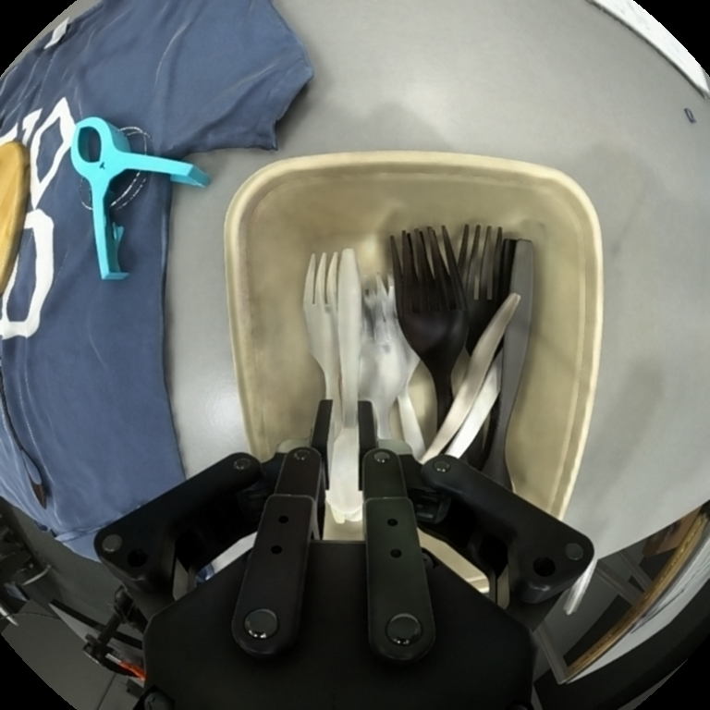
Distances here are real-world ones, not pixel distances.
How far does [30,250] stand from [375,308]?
267 mm

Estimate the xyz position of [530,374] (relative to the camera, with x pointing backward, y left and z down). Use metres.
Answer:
(-0.142, -0.090, 0.010)

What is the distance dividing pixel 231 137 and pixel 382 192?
0.096 metres

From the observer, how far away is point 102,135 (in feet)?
0.353

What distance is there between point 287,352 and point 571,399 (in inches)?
5.16

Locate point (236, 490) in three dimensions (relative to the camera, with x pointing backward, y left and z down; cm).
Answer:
(-8.1, 3.5, 4.0)

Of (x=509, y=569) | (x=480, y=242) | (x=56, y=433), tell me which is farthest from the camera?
(x=56, y=433)

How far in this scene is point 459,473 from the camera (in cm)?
8.5

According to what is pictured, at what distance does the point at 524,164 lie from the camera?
0.299 feet

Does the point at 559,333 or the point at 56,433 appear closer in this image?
the point at 559,333

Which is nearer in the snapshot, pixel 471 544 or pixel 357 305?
pixel 471 544

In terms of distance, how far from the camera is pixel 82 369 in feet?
0.521

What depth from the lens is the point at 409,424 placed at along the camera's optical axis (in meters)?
0.156

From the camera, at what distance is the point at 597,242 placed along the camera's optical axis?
0.311ft

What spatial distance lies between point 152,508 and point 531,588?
97 mm

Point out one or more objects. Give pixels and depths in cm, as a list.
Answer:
- turquoise peg [113, 150]: 11.1 cm
- white plastic fork [383, 378]: 14.6 cm

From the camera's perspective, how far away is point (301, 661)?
3.6cm

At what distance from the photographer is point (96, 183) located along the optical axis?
11.5 centimetres
